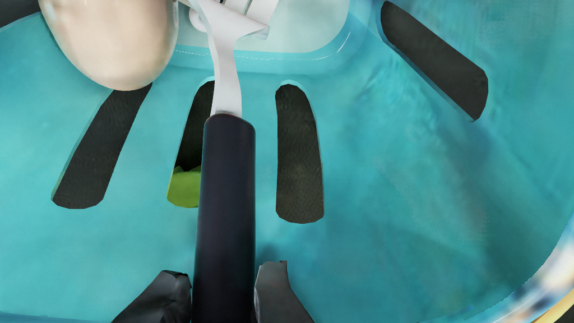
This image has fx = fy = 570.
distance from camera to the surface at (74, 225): 155 mm
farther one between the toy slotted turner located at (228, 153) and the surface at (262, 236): the surface at (262, 236)
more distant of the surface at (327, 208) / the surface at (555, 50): the surface at (327, 208)
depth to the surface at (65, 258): 146 mm
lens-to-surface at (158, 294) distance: 104 mm
